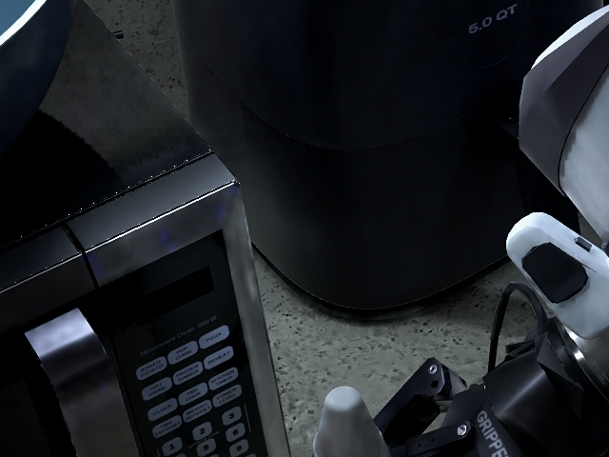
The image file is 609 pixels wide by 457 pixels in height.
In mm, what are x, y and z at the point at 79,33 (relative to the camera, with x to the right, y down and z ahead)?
(-128, -111, 918)

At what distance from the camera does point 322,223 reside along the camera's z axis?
41.74 inches

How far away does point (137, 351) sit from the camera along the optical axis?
0.838 metres

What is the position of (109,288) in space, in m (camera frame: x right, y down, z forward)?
(-0.097, 0.030, 0.802)

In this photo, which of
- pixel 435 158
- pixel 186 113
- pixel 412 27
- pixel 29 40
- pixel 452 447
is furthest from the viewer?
pixel 186 113

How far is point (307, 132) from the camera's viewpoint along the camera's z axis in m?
1.011

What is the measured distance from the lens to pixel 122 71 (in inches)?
34.98

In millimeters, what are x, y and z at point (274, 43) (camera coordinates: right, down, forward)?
(-18, -113, 978)

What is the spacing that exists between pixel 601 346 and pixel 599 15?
0.173 meters

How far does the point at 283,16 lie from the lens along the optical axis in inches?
37.71

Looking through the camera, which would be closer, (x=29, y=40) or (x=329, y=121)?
(x=29, y=40)

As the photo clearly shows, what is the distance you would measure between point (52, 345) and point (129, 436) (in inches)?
2.68

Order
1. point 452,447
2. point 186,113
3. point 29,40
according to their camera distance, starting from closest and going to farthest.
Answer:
1. point 29,40
2. point 452,447
3. point 186,113

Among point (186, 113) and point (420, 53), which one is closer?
point (420, 53)

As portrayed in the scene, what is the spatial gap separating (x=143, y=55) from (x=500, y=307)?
420 mm

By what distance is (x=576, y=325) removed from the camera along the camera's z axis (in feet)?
2.611

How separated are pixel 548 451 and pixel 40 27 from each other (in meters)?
0.326

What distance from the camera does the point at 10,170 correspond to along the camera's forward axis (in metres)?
0.838

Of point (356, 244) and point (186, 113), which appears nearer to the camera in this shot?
point (356, 244)

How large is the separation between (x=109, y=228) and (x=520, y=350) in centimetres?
22.6

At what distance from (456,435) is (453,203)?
0.808 feet

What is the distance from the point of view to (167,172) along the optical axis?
0.823 metres

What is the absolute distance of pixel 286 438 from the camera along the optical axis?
0.957m
